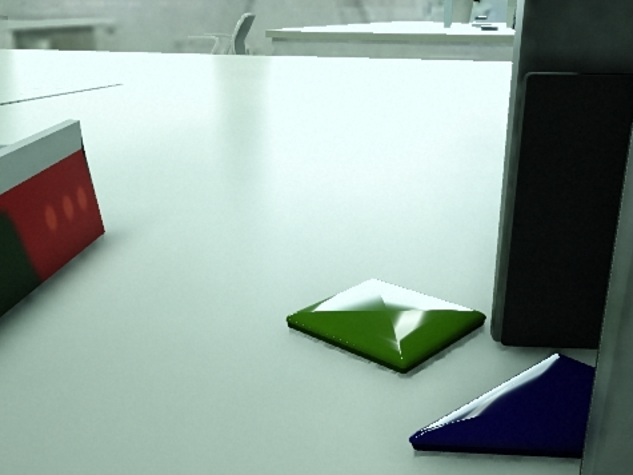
the green tangram square near 352,326 compared to the spot at pixel 59,127, nearer: the green tangram square near 352,326
further back: the spot at pixel 397,447 or the spot at pixel 169,330: the spot at pixel 169,330
range to the spot at pixel 19,99: 489 millimeters
